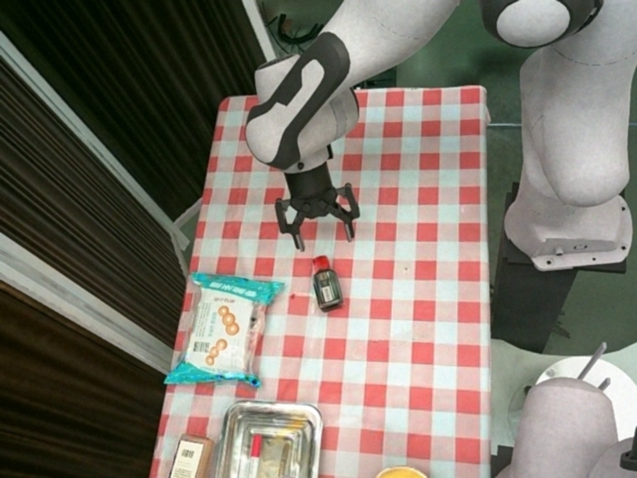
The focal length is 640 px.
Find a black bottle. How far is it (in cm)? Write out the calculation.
Location: (322, 289)
Edges: (322, 269), (333, 310)
Span in the image = √((333 − 322)² + (310 − 269)²) = 42 px
True span ≈ 8.0 cm
Depth = focal length × true span / span in the image = 640 × 8.0 / 42 = 121.9 cm
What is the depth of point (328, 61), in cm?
76.0
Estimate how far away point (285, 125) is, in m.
0.856
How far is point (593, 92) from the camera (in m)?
0.765
